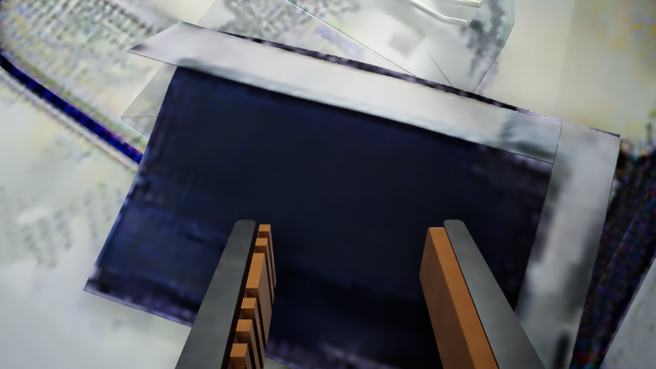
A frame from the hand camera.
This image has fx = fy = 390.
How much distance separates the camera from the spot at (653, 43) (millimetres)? 102 mm
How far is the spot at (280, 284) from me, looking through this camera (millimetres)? 88 mm
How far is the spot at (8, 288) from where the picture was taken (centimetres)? 9.3 cm
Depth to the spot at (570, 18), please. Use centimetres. 10.4 cm
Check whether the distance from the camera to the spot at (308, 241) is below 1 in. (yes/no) no
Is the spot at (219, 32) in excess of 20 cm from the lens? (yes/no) no
